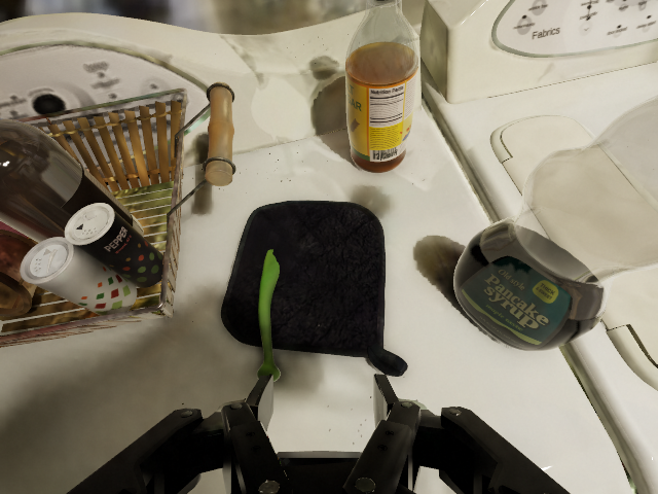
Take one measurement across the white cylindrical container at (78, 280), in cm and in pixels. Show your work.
Physical span ≈ 4.3 cm
Endpoints: (69, 301), (90, 255)
Span in the image = √((90 − 69)² + (301 − 255)²) = 51 px
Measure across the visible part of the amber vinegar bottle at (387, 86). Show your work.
Physical span ≈ 6.8 cm
Endpoints: (345, 86), (416, 86)
Span in the image = 416 − 345 = 71 px
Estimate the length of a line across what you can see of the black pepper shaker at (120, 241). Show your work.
Physical span ≈ 4.2 cm
Endpoints: (105, 265), (131, 225)
Span in the image = √((131 − 105)² + (265 − 225)²) = 48 px
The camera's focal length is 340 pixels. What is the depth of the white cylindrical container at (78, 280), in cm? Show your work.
Depth = focal length × physical span / span in the image = 340 × 4.3 / 51 = 28.7 cm
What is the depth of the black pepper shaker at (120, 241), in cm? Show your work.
Depth = focal length × physical span / span in the image = 340 × 4.2 / 48 = 29.8 cm
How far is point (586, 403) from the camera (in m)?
0.269
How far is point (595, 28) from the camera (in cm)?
41.9
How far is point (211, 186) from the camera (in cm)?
42.3
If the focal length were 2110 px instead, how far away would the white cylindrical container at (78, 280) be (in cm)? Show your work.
Depth = focal length × physical span / span in the image = 2110 × 4.3 / 51 = 177.9 cm
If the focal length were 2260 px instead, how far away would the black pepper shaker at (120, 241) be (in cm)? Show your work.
Depth = focal length × physical span / span in the image = 2260 × 4.2 / 48 = 197.8 cm
